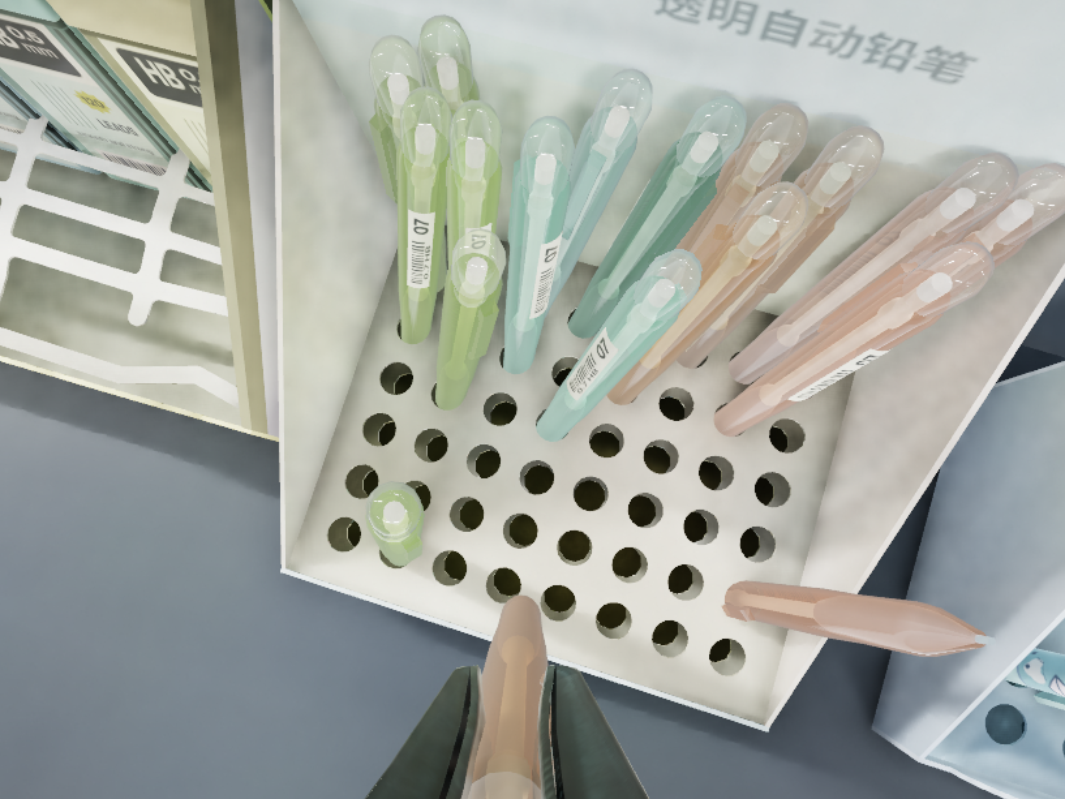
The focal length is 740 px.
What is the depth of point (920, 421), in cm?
17.4
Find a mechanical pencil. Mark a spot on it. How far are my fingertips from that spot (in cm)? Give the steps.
Where the fingertips would meet: pixel (510, 710), depth ≈ 9.6 cm
Mechanical pencil: pixel (653, 237), depth ≈ 16.7 cm
Ahead = object depth - fingertip depth = 16.7 - 9.6 = 7.1 cm
Right of the fingertips ≈ 3.1 cm
Down from the fingertips ≈ -8.1 cm
Total distance = sqrt(ahead^2 + right^2 + down^2) = sqrt(7.1^2 + 3.1^2 + (-8.1)^2) = 11.2 cm
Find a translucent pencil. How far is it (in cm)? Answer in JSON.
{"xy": [875, 309], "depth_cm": 14.4}
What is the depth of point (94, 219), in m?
0.246
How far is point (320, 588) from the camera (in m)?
0.268
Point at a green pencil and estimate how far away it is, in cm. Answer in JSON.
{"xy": [424, 224], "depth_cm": 16.8}
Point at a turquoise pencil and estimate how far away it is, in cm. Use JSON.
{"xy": [539, 254], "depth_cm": 16.4}
